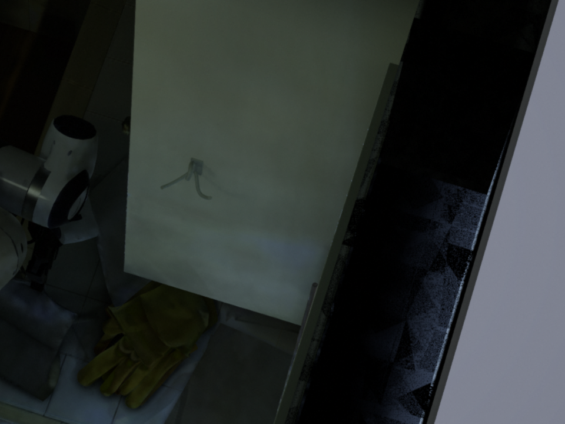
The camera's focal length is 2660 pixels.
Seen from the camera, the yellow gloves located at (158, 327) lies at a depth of 4.36 meters.
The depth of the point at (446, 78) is 3.04 meters.
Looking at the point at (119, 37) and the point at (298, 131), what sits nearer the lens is the point at (298, 131).
